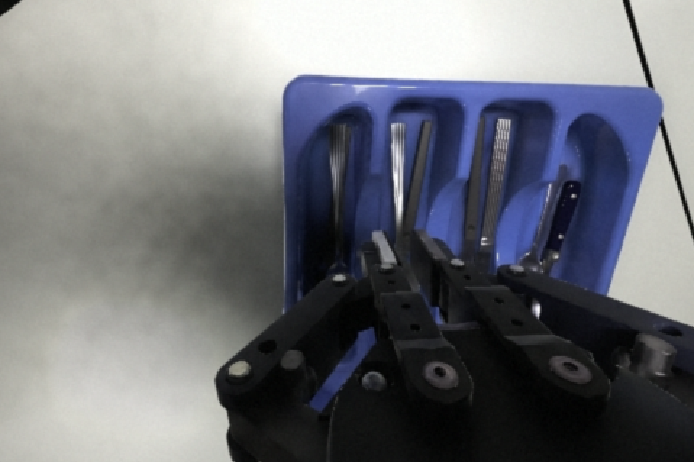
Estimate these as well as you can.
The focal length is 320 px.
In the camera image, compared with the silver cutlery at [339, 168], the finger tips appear lower.
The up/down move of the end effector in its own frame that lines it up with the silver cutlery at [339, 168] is 0.018 m up.
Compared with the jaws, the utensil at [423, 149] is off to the right.
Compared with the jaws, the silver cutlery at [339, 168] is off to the left.
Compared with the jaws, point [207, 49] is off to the left.
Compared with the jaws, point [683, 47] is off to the right.
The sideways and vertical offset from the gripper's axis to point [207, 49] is 0.139 m left and 0.116 m up.
